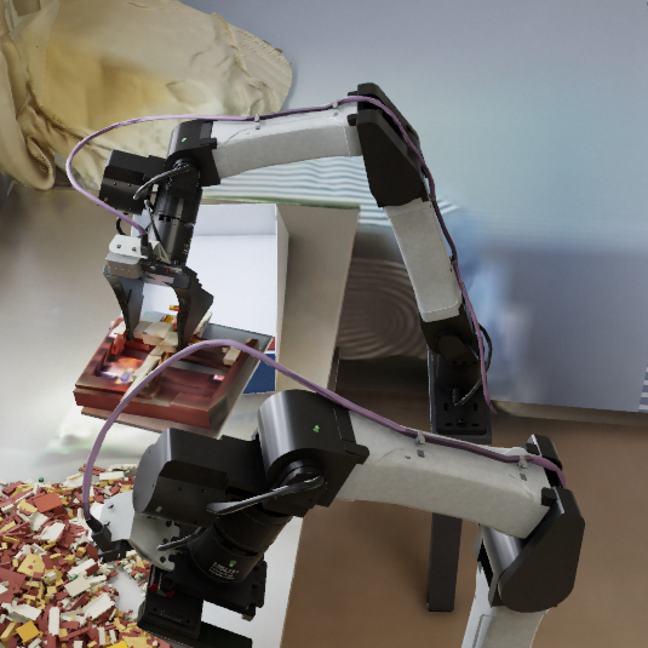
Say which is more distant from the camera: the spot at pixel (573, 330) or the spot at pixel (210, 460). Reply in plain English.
The farther one is the spot at pixel (573, 330).
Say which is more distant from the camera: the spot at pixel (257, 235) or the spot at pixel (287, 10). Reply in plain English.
The farther one is the spot at pixel (287, 10).
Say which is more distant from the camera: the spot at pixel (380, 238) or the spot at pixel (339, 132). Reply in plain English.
The farther one is the spot at pixel (380, 238).
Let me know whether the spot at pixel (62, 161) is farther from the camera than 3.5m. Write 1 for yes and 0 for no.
0
